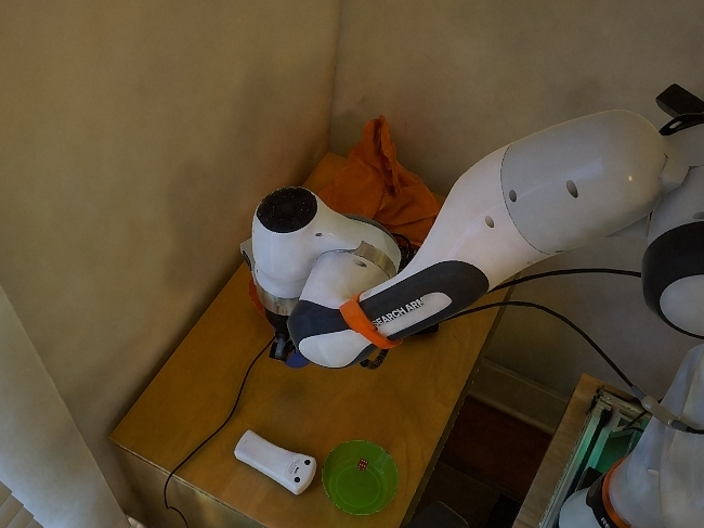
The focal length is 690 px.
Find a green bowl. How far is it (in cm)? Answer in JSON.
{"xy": [346, 485], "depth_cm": 109.9}
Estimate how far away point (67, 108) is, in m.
0.744
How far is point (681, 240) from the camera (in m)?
0.499
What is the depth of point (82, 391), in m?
1.032
